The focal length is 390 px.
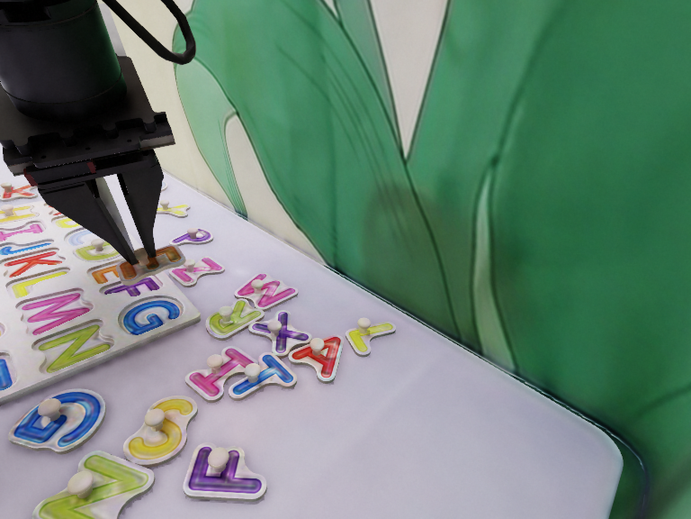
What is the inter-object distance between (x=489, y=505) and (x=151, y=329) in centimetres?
26.1

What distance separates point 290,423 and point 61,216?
372 mm

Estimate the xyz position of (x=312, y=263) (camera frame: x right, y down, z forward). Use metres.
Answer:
(-0.035, 0.004, 0.410)

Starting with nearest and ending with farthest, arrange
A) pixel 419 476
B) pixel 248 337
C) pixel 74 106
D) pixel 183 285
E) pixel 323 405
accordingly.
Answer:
1. pixel 74 106
2. pixel 419 476
3. pixel 323 405
4. pixel 248 337
5. pixel 183 285

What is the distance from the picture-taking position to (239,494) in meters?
0.206

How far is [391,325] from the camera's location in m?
0.332

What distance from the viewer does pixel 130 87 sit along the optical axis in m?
0.231

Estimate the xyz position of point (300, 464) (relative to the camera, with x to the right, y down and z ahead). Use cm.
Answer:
(-2.6, 11.9, 22.6)

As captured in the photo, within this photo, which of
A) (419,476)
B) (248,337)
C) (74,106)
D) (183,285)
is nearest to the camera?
(74,106)

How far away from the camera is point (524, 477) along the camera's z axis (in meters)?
0.232

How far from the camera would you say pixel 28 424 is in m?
0.228

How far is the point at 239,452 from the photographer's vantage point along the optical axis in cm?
22.5

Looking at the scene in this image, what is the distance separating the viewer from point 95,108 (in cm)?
20.9

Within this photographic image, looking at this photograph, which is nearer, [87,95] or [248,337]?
[87,95]

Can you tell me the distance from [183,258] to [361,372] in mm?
156

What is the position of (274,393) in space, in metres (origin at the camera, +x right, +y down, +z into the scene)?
(-0.049, 0.092, 0.267)

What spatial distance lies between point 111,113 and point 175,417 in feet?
0.596

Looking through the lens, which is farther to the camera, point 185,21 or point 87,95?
point 185,21

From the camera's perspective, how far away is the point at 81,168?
20.7 cm

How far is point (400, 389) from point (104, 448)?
0.616 feet

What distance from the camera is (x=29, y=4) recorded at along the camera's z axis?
17.2cm

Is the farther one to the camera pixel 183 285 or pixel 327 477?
pixel 183 285

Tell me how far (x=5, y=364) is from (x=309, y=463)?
0.713ft
